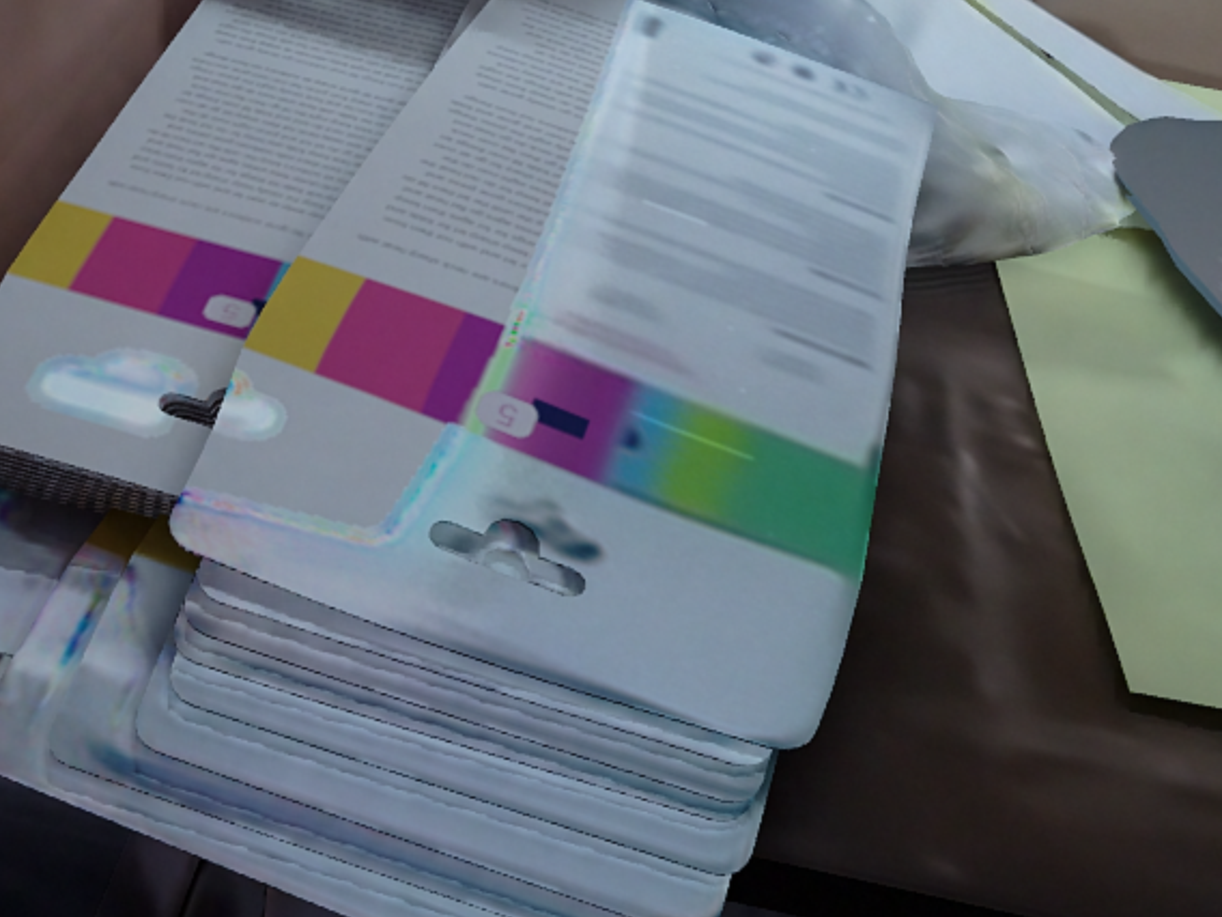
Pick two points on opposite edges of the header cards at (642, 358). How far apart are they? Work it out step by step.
Physical span ≈ 14.9 cm
Endpoints: (305, 244), (883, 440)
Span in the image = √((883 − 305)² + (440 − 244)²) = 610 px
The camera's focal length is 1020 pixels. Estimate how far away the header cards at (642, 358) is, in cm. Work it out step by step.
Distance = focal length × physical span / span in the image = 1020 × 14.9 / 610 = 24.9 cm
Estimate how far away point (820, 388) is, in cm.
25.4
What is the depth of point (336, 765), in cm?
19.9
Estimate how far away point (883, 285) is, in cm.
28.0
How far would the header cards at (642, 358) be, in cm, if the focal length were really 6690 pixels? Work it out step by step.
Distance = focal length × physical span / span in the image = 6690 × 14.9 / 610 = 163.4 cm
